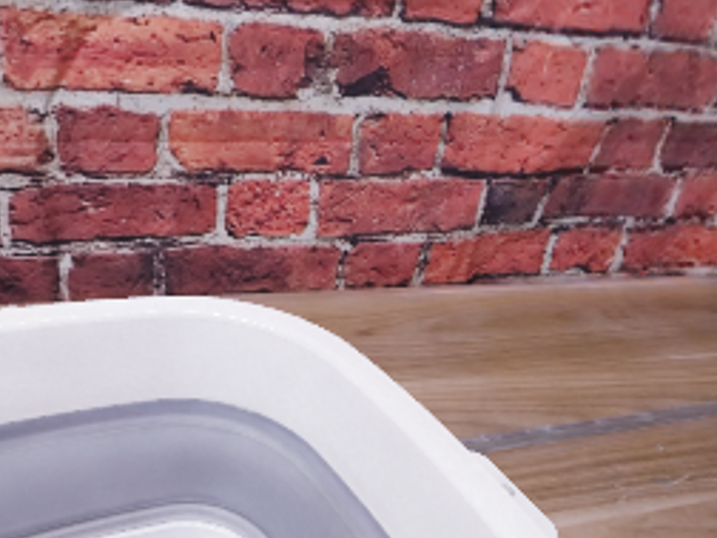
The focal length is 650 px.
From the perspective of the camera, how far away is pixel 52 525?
0.783ft

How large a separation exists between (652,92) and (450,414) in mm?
458

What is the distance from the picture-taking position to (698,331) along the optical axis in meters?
0.787

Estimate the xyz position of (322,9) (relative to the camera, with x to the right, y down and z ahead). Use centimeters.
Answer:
(-3.5, -22.4, 59.7)

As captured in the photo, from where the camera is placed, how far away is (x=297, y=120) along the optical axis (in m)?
0.631

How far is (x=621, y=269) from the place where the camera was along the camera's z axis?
0.893 meters

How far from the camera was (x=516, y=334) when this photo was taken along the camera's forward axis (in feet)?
2.308

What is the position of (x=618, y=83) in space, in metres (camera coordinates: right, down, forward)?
(0.271, -0.192, 0.754)

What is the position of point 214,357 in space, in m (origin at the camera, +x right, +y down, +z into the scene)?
(-0.058, 0.036, 0.251)

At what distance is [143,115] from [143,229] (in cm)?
10.7

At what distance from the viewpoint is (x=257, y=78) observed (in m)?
0.595

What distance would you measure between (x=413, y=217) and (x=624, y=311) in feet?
0.927

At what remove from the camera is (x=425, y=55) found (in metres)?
0.662

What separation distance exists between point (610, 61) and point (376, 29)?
268mm

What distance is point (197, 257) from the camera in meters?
0.648

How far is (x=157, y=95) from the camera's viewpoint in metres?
0.561
